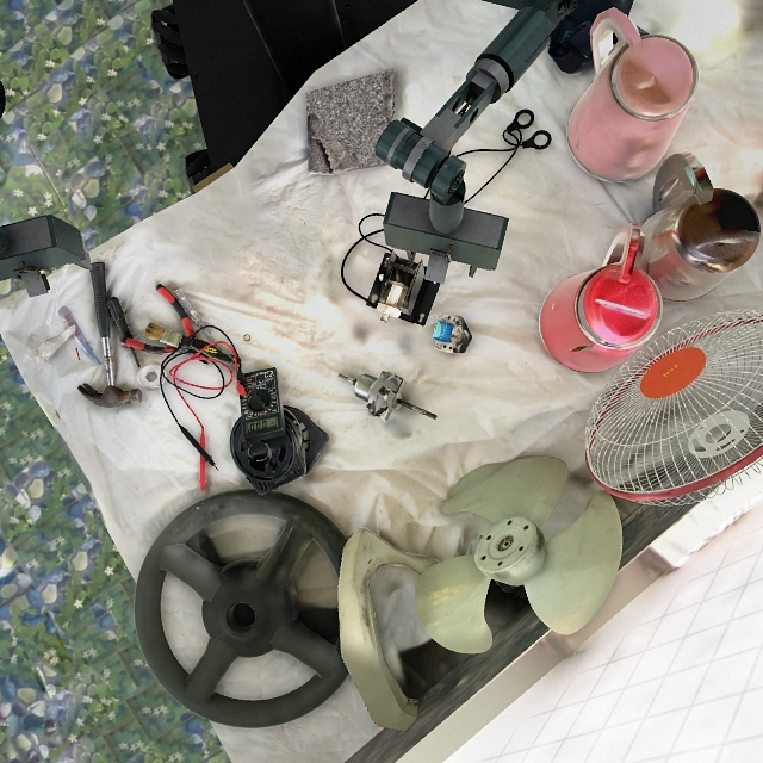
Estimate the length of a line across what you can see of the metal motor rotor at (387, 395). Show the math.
Real span ≈ 8.2 cm
Edges: (368, 412), (405, 380)
Span in the image = √((405 − 368)² + (412 − 380)²) = 49 px
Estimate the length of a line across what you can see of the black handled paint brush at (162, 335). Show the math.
Real span ≈ 7.0 cm
Edges: (145, 328), (182, 343)
Span in the image = √((182 − 145)² + (343 − 328)²) = 40 px
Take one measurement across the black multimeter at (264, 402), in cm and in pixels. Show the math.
Real span ≈ 7.2 cm
Edges: (240, 405), (282, 400)
Span in the image = √((282 − 240)² + (405 − 400)²) = 42 px
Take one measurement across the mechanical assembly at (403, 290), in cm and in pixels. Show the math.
Real span ≈ 10.7 cm
Edges: (375, 280), (433, 302)
Span in the image = √((433 − 375)² + (302 − 280)²) = 62 px
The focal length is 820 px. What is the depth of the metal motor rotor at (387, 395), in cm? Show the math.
Depth = focal length × real span / span in the image = 820 × 8.2 / 49 = 137.2 cm
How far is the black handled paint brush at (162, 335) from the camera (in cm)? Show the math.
Depth = focal length × real span / span in the image = 820 × 7.0 / 40 = 143.5 cm
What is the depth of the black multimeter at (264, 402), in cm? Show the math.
Depth = focal length × real span / span in the image = 820 × 7.2 / 42 = 140.6 cm
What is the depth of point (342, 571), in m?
1.37
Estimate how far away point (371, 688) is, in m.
1.33
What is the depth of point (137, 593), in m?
1.41
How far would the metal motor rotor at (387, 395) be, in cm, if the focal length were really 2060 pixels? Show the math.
Depth = focal length × real span / span in the image = 2060 × 8.2 / 49 = 344.7 cm
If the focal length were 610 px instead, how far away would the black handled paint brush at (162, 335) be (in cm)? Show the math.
Depth = focal length × real span / span in the image = 610 × 7.0 / 40 = 106.8 cm
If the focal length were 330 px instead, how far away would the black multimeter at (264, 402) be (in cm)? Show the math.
Depth = focal length × real span / span in the image = 330 × 7.2 / 42 = 56.6 cm
